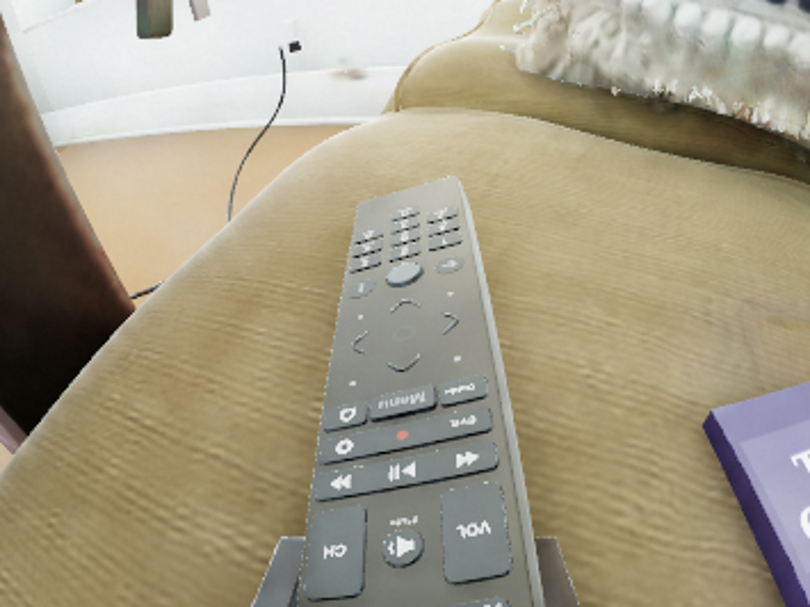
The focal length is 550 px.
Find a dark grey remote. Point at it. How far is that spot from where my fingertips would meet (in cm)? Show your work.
Where the fingertips would meet: pixel (418, 570), depth: about 11.2 cm
Dark grey remote: pixel (405, 350), depth: about 13.5 cm
Forward = object depth - fingertip depth = 13.5 - 11.2 = 2.3 cm
Right of the fingertips: about -0.4 cm
Down from the fingertips: about -4.8 cm
Straight-line distance = sqrt(forward^2 + right^2 + down^2) = sqrt(2.3^2 + (-0.4)^2 + (-4.8)^2) = 5.3 cm
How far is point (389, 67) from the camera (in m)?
1.40
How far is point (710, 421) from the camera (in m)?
0.15
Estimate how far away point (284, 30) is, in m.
1.38
